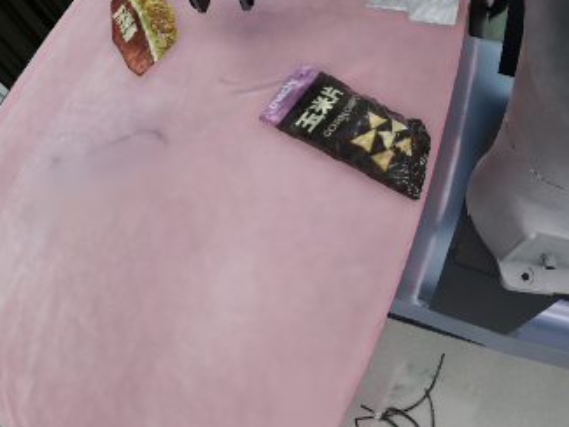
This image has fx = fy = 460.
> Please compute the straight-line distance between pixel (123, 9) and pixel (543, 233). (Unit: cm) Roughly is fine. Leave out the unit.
67
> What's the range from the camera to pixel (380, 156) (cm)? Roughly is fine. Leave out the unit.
47
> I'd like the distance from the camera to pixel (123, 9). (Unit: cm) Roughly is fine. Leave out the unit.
66
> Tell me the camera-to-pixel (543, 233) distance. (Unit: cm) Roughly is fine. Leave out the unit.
33
